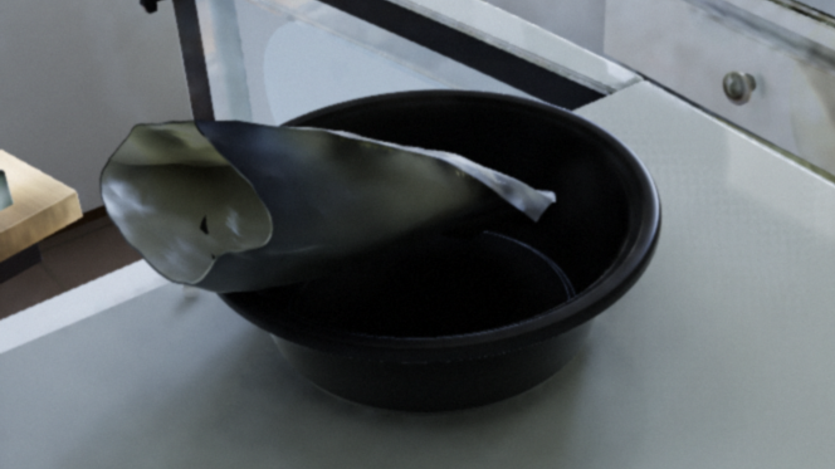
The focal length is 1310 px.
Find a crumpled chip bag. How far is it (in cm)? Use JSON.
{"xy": [301, 184], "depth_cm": 43.5}
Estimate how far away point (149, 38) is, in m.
2.291
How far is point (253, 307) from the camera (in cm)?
45.8
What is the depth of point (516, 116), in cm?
57.0
